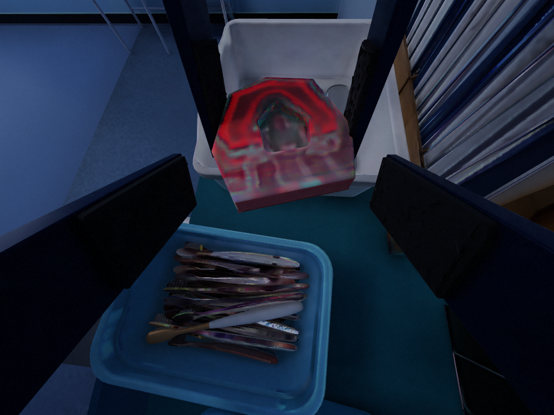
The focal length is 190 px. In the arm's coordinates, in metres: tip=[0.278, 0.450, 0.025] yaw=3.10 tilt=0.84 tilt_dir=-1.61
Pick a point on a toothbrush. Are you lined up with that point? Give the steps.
Toothbrush: at (285, 273)
Spot straight below the gripper: (282, 187)
Offset right in the picture: about 0.003 m
Offset up in the picture: about -0.044 m
Picture right, in the arm's axes = (cos(yaw), sin(yaw)) = (cos(3.10), sin(3.10)) = (-0.999, 0.042)
Picture up, in the arm's axes = (-sin(yaw), cos(yaw)) = (-0.042, -0.999)
Move = offset right * picture right + offset up * picture up = 0.003 * (-0.999, 0.042) + (-0.044) * (-0.042, -0.999) = (-0.001, 0.044) m
Goal = tip + move = (0.278, 0.450) + (-0.001, 0.044) = (0.277, 0.494) m
Distance to move = sqrt((-0.001)^2 + 0.044^2) = 0.044 m
Lined up (within 0.02 m)? 0.044 >= 0.02, so no
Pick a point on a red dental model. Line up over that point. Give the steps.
Red dental model: at (261, 147)
Spot straight below the gripper: (282, 187)
Offset right in the picture: about -0.011 m
Offset up in the picture: about 0.018 m
Picture right, in the arm's axes = (cos(yaw), sin(yaw)) = (cos(3.10), sin(3.10)) = (-0.999, 0.042)
Picture up, in the arm's axes = (-sin(yaw), cos(yaw)) = (-0.042, -0.999)
Move = offset right * picture right + offset up * picture up = -0.011 * (-0.999, 0.042) + 0.018 * (-0.042, -0.999) = (0.010, -0.018) m
Goal = tip + move = (0.278, 0.450) + (0.010, -0.018) = (0.288, 0.432) m
Distance to move = sqrt(0.010^2 + (-0.018)^2) = 0.021 m
Lined up before the move (within 0.02 m)? 0.021 >= 0.02, so no
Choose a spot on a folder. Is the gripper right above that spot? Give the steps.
Folder: at (456, 66)
Spot straight below the gripper: (282, 187)
Offset right in the picture: about 0.199 m
Offset up in the picture: about 0.190 m
Picture right, in the arm's axes = (cos(yaw), sin(yaw)) = (cos(3.10), sin(3.10)) = (-0.999, 0.042)
Picture up, in the arm's axes = (-sin(yaw), cos(yaw)) = (-0.042, -0.999)
Move = offset right * picture right + offset up * picture up = 0.199 * (-0.999, 0.042) + 0.190 * (-0.042, -0.999) = (-0.207, -0.181) m
Goal = tip + move = (0.278, 0.450) + (-0.207, -0.181) = (0.071, 0.269) m
Distance to move = sqrt((-0.207)^2 + (-0.181)^2) = 0.275 m
Lined up (within 0.02 m)? 0.275 >= 0.02, so no
